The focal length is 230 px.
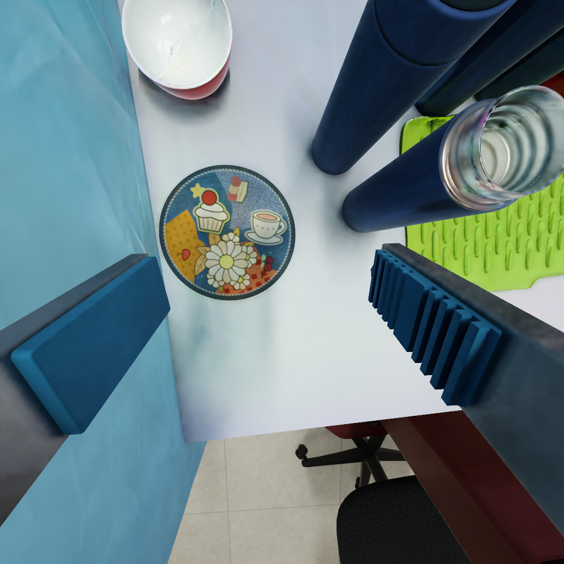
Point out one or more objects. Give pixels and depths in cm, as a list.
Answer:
- open dark blue thermos (473, 149): 12.0 cm
- round printed placemat (213, 206): 31.2 cm

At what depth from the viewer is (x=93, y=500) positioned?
181 mm

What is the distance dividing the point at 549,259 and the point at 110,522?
0.603m

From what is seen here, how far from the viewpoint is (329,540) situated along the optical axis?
1293 millimetres

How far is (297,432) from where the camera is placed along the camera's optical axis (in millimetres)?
1192

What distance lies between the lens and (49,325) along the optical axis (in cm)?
4.4

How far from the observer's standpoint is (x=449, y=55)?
121 millimetres

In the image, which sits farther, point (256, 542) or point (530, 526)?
point (256, 542)

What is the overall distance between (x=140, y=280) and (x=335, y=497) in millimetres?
1693

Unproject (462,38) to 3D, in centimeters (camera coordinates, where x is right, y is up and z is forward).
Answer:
(8.6, 11.6, 11.1)

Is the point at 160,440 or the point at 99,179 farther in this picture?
the point at 160,440

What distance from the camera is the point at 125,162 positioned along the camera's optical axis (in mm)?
248

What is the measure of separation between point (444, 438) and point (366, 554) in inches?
23.82

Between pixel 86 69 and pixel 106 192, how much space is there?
0.097 meters

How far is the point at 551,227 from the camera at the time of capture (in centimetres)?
33.6

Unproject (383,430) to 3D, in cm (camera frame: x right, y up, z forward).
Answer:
(36.8, -53.7, 84.5)

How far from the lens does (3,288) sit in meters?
0.125

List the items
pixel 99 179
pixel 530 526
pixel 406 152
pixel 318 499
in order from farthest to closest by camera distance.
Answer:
pixel 318 499 → pixel 530 526 → pixel 99 179 → pixel 406 152
